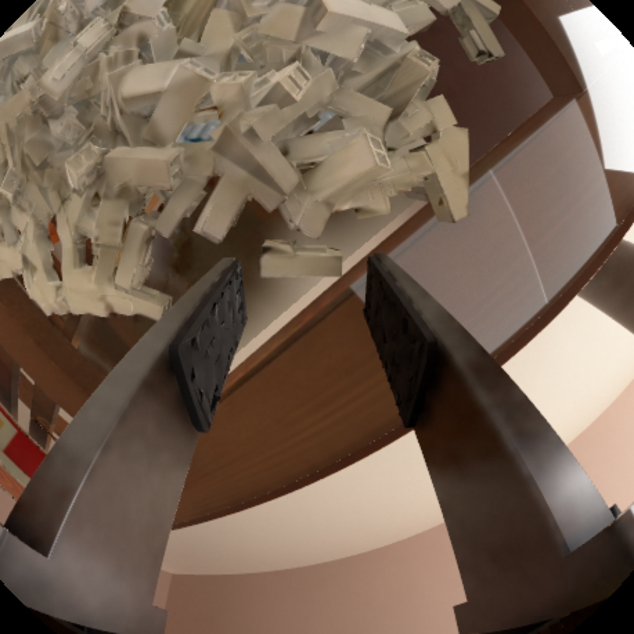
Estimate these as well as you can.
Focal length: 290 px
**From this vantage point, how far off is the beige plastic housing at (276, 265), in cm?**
~9.3 centimeters

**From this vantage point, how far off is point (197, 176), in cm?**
~7.6 centimeters

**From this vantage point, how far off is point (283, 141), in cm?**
~7.4 centimeters

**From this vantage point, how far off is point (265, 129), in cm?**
~6.0 centimeters

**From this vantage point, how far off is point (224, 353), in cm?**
~6.9 centimeters

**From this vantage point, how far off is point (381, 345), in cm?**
~7.5 centimeters

